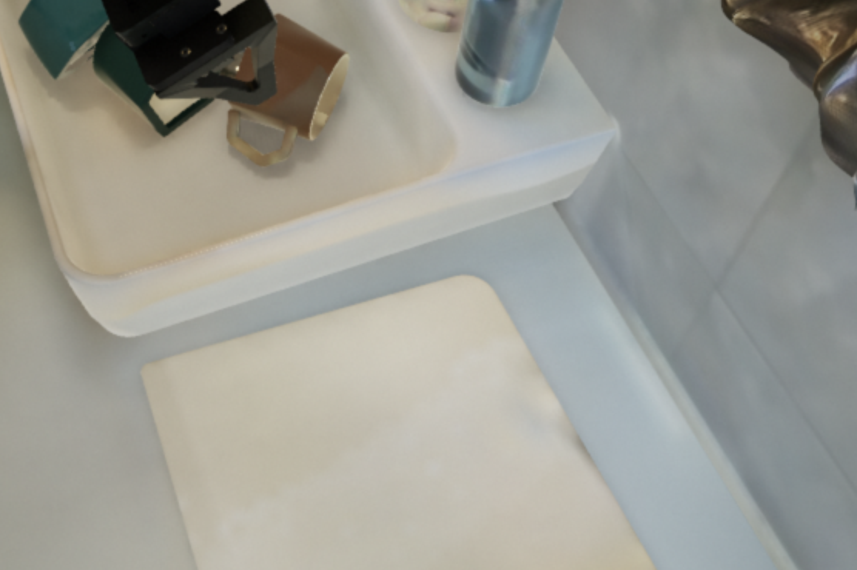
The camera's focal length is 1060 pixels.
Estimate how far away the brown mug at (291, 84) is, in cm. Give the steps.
Physical size ≈ 11.7 cm
Edges: (251, 161), (318, 35)
Size in the image = √((318 - 251)² + (161 - 35)²) = 143 px
Depth = focal length × physical size / size in the image = 1060 × 11.7 / 143 = 86.7 cm
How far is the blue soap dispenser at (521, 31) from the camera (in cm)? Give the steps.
Physical size ≈ 6.5 cm
Edges: (464, 19), (553, 38)
Size in the image = √((553 - 464)² + (38 - 19)²) = 91 px
Depth = focal length × physical size / size in the image = 1060 × 6.5 / 91 = 75.7 cm
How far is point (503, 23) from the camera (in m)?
0.739
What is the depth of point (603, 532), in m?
0.751
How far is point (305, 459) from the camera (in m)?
0.772
